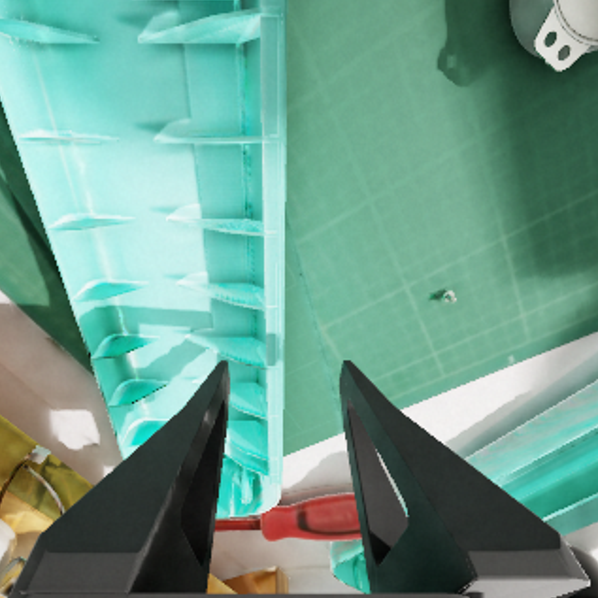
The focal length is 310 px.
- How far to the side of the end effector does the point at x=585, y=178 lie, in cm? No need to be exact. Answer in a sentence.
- The sideways correction needed to align the end effector with the point at x=585, y=178 is 14 centimetres to the right.
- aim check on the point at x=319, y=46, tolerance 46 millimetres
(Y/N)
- N
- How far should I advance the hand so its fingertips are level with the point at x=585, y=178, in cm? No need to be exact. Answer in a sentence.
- The along-axis distance from the fingertips to the point at x=585, y=178 works out to 7 centimetres.
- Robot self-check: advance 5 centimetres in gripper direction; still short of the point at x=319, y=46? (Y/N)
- Y
